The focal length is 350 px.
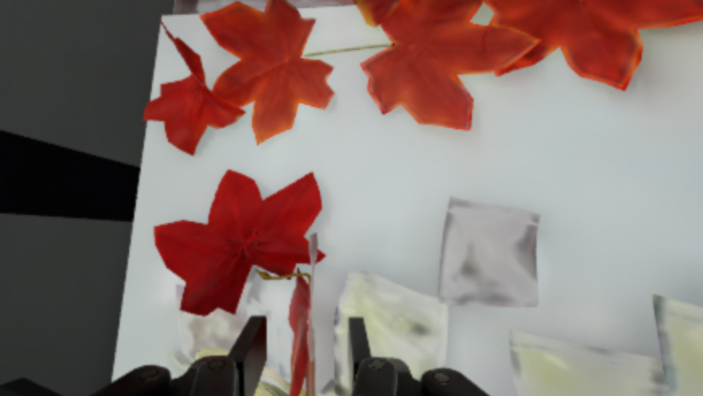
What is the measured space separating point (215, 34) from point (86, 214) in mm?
594

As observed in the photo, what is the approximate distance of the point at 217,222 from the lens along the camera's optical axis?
0.266 metres

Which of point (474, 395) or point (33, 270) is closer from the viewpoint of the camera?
point (474, 395)

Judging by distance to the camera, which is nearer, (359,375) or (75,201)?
(359,375)

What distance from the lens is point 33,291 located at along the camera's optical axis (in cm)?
119.4

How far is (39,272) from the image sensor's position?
3.933ft

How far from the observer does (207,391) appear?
0.093 meters

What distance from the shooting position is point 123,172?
75.1 centimetres

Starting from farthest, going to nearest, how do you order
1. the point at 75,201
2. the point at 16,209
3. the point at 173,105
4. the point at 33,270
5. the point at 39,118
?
the point at 39,118, the point at 33,270, the point at 75,201, the point at 16,209, the point at 173,105

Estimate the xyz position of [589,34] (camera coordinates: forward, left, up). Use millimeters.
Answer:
(255, -160, 111)

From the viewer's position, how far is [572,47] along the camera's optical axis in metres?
0.258

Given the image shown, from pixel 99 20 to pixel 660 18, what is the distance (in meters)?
1.665

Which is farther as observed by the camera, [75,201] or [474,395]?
[75,201]

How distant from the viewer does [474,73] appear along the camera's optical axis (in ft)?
0.872

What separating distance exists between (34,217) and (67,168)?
90.3cm

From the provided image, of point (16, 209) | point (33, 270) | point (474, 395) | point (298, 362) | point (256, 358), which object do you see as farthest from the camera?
point (33, 270)

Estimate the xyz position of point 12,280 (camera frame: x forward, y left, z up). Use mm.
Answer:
(1215, 1275, -310)

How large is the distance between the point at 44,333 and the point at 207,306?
1.408 meters

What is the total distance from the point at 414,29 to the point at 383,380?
0.259 m

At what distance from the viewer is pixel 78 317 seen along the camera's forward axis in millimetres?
1150

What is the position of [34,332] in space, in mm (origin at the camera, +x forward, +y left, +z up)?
(1172, 1147, -485)

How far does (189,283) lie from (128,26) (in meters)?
1.421

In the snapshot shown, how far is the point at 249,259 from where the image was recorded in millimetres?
261
